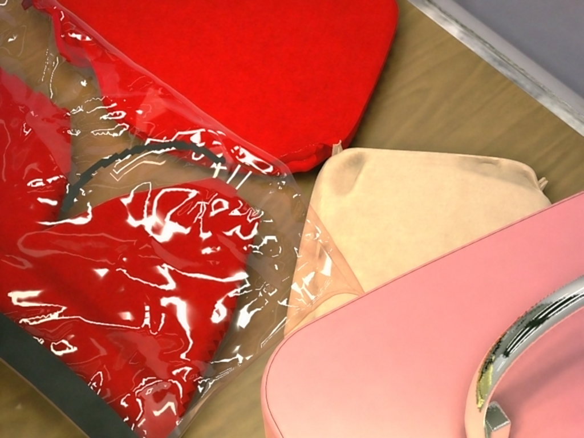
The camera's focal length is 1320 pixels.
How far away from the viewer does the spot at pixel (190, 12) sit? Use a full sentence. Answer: As far as I can tell, the spot at pixel (190, 12) is 682 mm from the camera.
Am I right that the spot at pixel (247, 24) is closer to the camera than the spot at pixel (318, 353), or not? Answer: no
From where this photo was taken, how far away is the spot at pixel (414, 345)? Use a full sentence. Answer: The camera is separated from the spot at pixel (414, 345) by 412 mm.
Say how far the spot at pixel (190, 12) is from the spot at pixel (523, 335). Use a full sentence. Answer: The spot at pixel (190, 12) and the spot at pixel (523, 335) sit about 363 mm from each other.
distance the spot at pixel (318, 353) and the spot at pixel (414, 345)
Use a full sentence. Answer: The segment joining the spot at pixel (318, 353) and the spot at pixel (414, 345) has a length of 30 mm.
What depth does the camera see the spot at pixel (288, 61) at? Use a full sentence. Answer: Relative to the camera, the spot at pixel (288, 61) sits at a depth of 658 mm.
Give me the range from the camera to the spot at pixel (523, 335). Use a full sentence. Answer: The scene depth at the spot at pixel (523, 335) is 369 mm.
